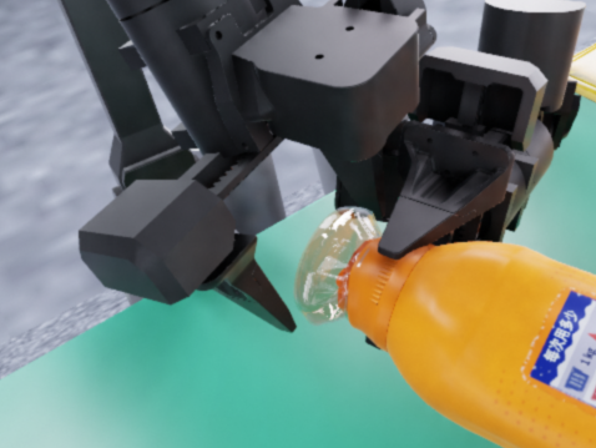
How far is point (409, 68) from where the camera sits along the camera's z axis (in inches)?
8.36

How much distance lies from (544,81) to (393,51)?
11.7 centimetres

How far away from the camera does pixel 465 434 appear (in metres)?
0.483

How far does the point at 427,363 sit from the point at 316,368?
311 mm

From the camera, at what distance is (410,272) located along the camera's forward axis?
0.261 meters

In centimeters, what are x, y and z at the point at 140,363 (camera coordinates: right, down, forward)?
(-15.2, 13.5, 56.4)

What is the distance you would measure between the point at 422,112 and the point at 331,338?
11.79 inches

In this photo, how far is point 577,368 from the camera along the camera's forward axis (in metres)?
0.221

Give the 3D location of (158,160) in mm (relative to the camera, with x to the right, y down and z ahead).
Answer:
(-119, -54, 506)

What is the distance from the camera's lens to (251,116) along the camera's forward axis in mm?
221

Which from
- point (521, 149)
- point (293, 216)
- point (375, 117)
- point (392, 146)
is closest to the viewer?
point (375, 117)

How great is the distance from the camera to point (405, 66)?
20.9 centimetres

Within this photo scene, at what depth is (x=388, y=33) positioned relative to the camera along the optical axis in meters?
0.210

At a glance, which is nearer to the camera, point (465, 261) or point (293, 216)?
point (465, 261)

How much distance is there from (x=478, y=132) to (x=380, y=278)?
0.306ft

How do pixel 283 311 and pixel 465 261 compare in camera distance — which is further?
pixel 283 311

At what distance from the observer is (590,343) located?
0.224 m
